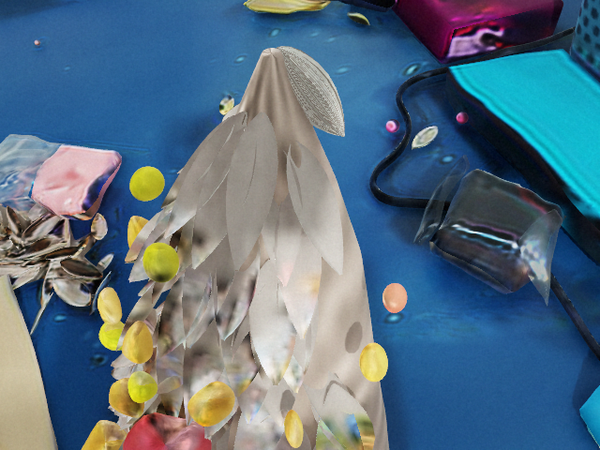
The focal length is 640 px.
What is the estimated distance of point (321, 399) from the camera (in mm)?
127

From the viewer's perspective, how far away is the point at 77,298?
302 millimetres

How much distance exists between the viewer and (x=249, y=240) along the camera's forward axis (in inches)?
3.98

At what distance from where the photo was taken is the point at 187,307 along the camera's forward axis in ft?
0.371

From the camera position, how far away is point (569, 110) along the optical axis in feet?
1.202

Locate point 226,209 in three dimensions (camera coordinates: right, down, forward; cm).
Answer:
(-1.2, -0.2, 10.1)

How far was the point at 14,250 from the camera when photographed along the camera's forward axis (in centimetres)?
31.8

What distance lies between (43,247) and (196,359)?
0.740 ft

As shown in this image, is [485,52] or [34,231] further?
[485,52]

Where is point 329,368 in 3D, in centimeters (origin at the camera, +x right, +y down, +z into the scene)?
(0.6, 2.8, 12.6)

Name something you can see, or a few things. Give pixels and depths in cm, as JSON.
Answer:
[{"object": "cone-shaped tree decoration", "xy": [281, 225], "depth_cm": 10.6}, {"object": "clear bag", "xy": [74, 179], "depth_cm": 32.9}, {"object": "black cable", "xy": [390, 201], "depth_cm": 34.1}, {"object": "black packet", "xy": [499, 224], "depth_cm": 30.3}]

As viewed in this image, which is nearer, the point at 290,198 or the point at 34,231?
the point at 290,198

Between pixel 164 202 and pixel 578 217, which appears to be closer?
pixel 164 202

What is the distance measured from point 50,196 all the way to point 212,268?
24.0 centimetres

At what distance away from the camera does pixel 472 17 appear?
0.412 m

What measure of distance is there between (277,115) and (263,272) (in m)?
0.027

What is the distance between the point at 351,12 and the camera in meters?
0.466
